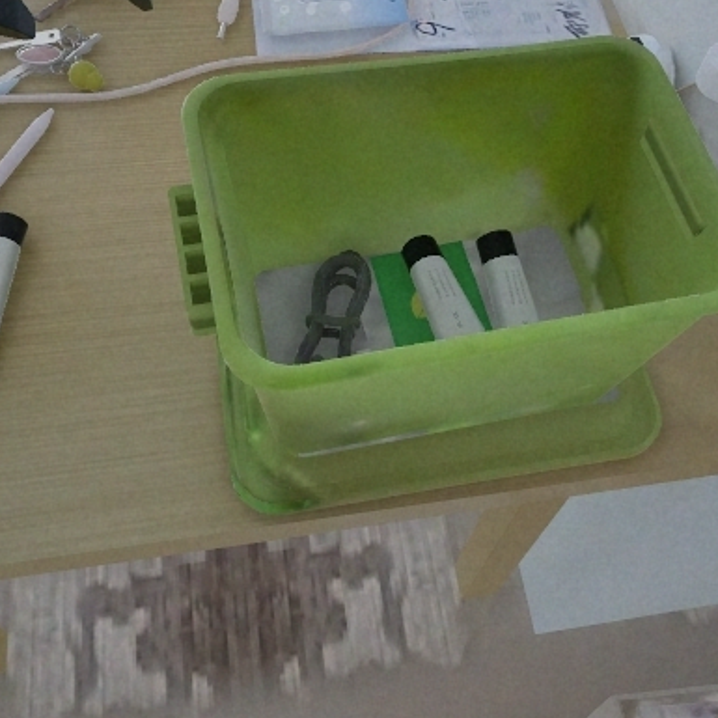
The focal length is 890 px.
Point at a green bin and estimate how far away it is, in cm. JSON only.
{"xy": [526, 110], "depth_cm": 53.1}
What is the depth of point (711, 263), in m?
0.46
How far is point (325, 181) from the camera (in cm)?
53.7
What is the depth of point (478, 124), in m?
0.53
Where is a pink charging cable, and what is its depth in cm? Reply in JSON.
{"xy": [30, 97], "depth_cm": 65.3}
